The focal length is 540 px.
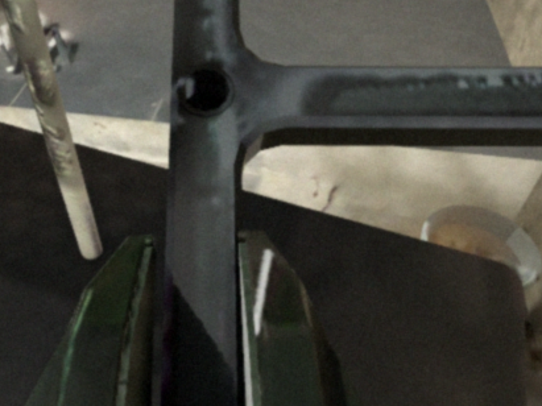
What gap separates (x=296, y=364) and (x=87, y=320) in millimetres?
29

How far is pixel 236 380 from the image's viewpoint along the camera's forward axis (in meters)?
0.09

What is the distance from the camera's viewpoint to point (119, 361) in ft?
0.22

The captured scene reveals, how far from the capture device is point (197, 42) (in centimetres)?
11.0

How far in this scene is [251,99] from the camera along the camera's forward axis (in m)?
0.11

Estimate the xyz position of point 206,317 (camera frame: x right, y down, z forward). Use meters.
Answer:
(-0.011, 0.019, 0.092)

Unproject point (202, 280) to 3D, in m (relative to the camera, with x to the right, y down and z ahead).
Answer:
(-0.012, 0.013, 0.094)

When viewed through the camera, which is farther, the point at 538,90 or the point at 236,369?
the point at 538,90

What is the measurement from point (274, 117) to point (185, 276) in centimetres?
3.5

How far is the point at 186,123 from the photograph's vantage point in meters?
0.10

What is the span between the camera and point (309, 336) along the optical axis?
0.234 ft

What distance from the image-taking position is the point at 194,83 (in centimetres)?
11.2

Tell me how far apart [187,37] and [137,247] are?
0.05 meters

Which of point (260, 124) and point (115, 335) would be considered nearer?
point (115, 335)

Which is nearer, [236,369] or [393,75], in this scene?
[236,369]

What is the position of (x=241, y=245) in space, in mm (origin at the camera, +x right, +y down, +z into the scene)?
(-5, 8, 96)

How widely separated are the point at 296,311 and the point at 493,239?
128.8 centimetres

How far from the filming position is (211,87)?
0.374 ft

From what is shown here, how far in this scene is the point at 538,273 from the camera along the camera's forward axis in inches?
45.54

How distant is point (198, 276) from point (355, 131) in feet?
0.14

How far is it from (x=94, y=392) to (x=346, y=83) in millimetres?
75
